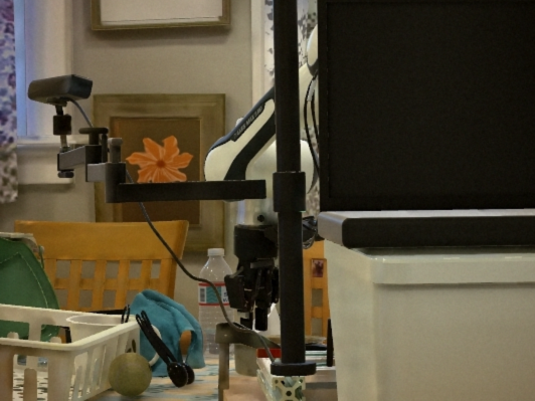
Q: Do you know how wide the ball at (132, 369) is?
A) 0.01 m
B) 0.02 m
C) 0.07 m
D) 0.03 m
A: C
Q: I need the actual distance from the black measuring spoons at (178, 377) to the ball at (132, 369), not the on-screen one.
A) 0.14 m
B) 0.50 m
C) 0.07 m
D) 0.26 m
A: A
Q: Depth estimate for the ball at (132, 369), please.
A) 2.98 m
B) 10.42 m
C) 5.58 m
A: A
